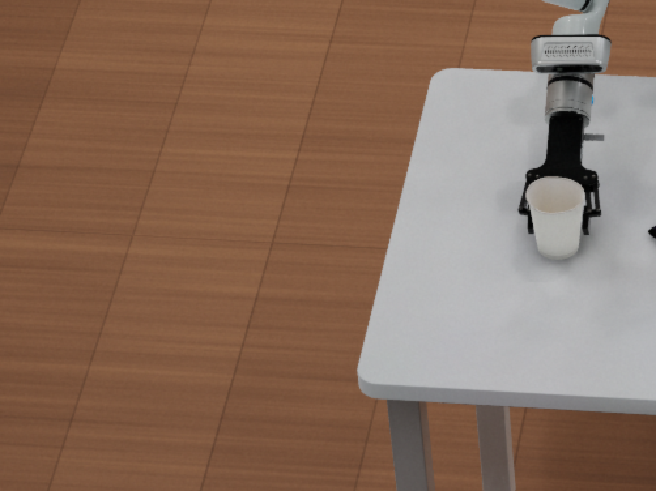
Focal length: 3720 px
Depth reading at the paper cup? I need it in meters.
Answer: 4.52
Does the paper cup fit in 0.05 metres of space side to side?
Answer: No.
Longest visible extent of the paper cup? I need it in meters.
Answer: 0.10
